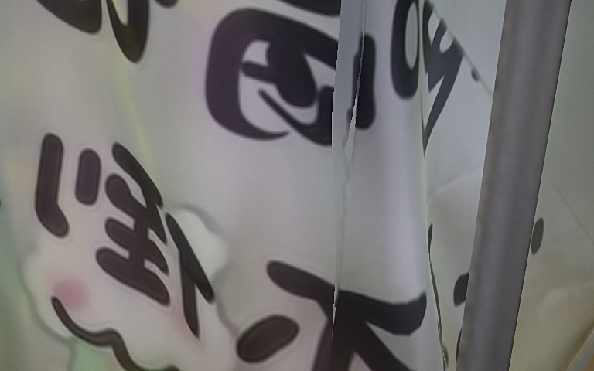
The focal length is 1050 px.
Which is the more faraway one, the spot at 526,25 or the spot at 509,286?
The spot at 509,286.
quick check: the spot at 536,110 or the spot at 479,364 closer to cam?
The spot at 536,110.
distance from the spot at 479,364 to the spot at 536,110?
97 millimeters.
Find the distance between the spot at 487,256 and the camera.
336 millimeters.
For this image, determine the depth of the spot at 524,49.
298 millimeters.
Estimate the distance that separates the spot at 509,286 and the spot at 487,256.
13 millimeters.
